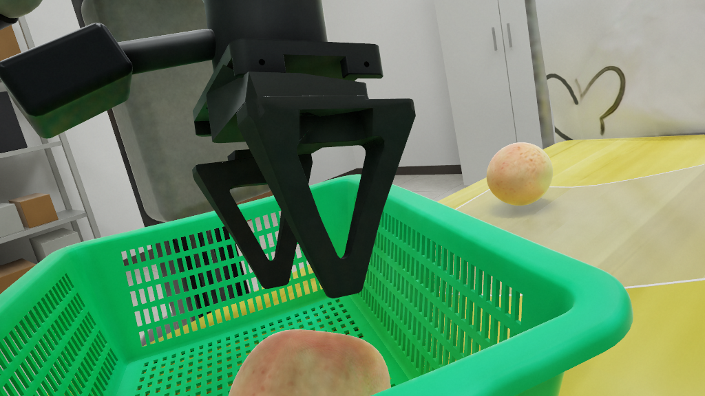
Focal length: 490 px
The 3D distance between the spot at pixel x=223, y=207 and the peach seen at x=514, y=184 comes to 39.1 centimeters.
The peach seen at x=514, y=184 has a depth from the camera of 56.2 centimeters.
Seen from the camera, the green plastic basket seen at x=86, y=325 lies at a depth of 37.2 centimeters.
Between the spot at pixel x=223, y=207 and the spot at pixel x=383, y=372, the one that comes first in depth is the spot at pixel x=383, y=372.
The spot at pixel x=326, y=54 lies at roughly 19.7 centimeters from the camera.
